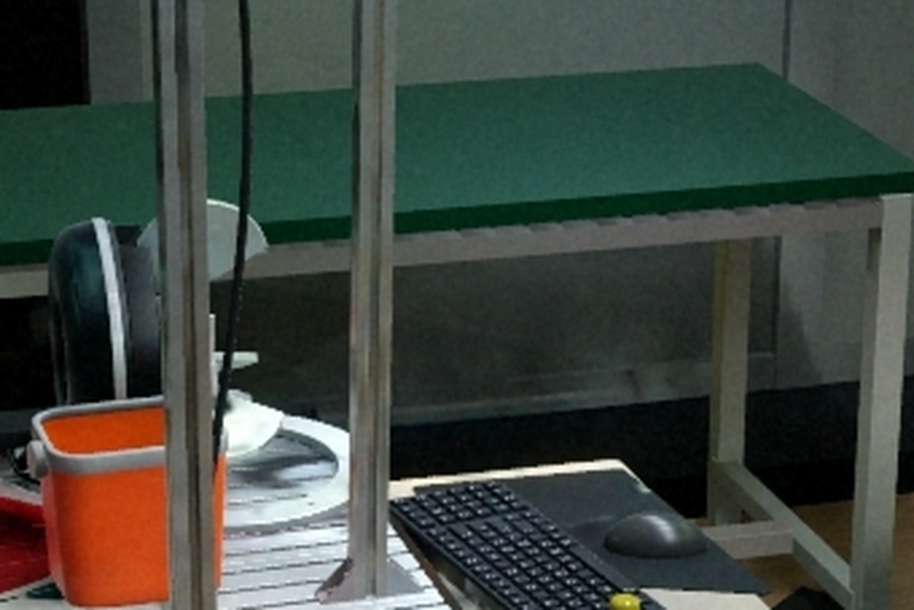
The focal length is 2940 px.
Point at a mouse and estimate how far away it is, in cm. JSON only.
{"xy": [692, 541], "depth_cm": 275.9}
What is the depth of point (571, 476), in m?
2.940
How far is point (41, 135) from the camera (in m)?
4.006
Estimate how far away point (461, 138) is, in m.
4.056
